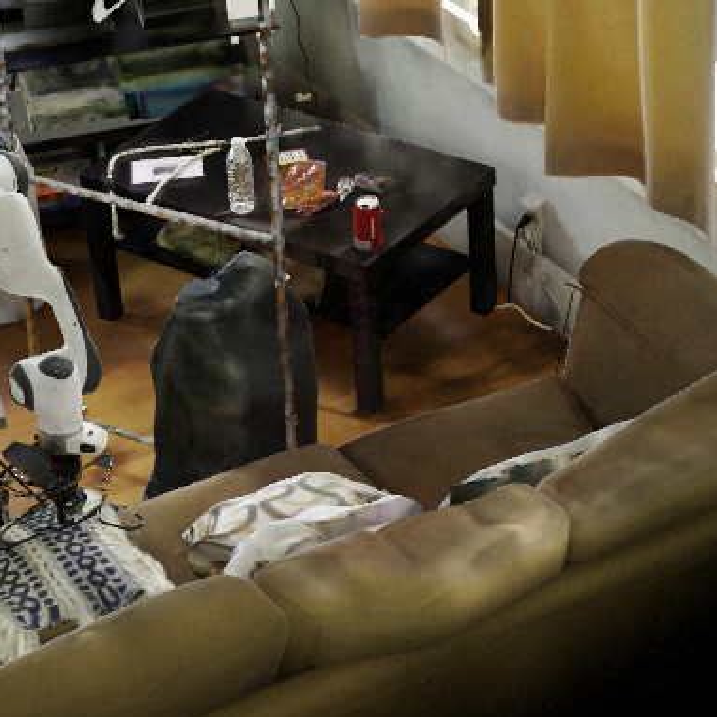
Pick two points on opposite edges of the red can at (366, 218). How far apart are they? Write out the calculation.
Real size ≈ 13.5 cm
Edge pixels: (365, 195), (369, 252)
Size in pixels = √((369 - 365)² + (252 - 195)²) = 57 px
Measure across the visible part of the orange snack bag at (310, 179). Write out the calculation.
Real size ≈ 13.0 cm
Edge pixels: (310, 161), (310, 214)
Size in pixels = 214 - 161 = 53 px
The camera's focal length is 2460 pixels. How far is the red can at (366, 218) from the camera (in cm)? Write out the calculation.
Distance = focal length × real size / size in pixels = 2460 × 13.5 / 57 = 582.6 cm
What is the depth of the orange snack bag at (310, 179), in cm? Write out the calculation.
Distance = focal length × real size / size in pixels = 2460 × 13.0 / 53 = 603.4 cm
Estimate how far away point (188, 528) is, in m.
4.98
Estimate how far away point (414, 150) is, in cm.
629.8
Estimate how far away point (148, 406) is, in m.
6.22
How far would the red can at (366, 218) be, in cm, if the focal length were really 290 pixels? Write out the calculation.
Distance = focal length × real size / size in pixels = 290 × 13.5 / 57 = 68.7 cm
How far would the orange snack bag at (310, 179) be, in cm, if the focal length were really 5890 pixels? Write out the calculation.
Distance = focal length × real size / size in pixels = 5890 × 13.0 / 53 = 1444.7 cm
